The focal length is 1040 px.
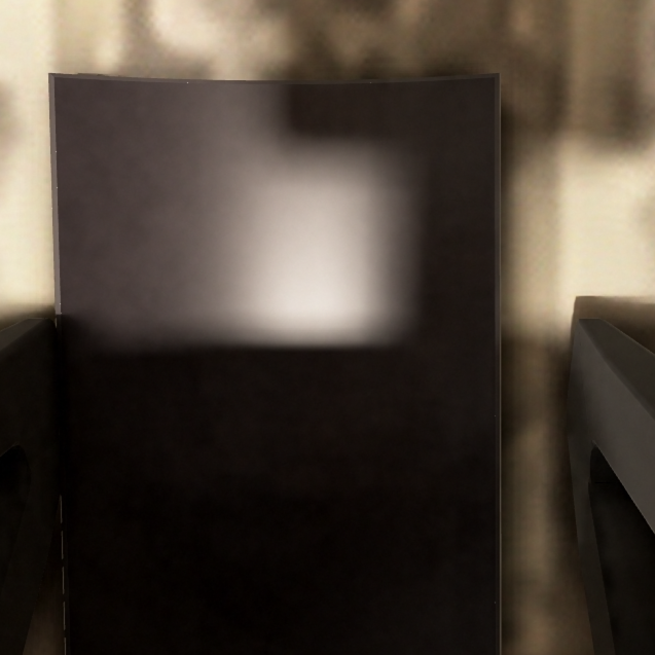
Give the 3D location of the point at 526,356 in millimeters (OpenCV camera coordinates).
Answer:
(24, 3, 122)

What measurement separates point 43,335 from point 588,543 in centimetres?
6.0

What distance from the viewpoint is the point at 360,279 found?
0.120 meters

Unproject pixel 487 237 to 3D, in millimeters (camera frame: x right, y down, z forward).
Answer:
(18, -10, 115)

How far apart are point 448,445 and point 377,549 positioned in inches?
0.59

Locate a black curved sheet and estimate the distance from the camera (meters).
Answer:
(326, 550), 0.123 meters

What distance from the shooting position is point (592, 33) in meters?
0.118

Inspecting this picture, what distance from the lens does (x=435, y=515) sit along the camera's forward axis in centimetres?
12.0

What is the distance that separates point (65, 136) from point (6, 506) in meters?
0.039

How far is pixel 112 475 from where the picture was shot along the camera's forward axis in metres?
0.120

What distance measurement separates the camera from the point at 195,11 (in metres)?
0.120

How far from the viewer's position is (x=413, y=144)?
0.117 meters

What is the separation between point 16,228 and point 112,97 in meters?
0.019

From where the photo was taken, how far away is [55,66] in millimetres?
121

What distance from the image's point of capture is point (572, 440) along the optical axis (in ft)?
0.374
